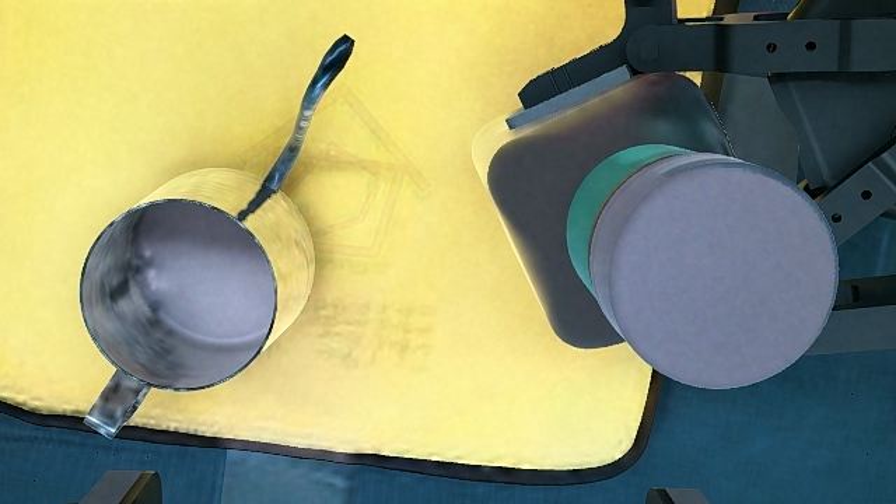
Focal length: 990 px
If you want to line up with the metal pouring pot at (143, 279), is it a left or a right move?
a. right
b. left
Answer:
b.
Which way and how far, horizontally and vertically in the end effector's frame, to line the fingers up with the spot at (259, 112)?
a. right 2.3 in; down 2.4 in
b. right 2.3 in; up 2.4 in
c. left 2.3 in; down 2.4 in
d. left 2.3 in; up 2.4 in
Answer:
d.
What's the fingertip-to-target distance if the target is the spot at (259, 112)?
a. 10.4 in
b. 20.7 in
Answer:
a.
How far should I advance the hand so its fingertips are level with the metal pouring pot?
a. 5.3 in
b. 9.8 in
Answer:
b.
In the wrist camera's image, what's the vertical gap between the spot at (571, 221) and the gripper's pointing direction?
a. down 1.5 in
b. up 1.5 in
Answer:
b.
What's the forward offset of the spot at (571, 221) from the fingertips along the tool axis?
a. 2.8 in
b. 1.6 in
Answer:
a.
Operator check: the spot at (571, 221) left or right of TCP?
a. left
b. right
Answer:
b.
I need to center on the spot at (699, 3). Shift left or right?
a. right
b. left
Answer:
a.
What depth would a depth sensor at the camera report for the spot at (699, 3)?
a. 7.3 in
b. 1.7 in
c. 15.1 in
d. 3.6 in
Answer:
c.
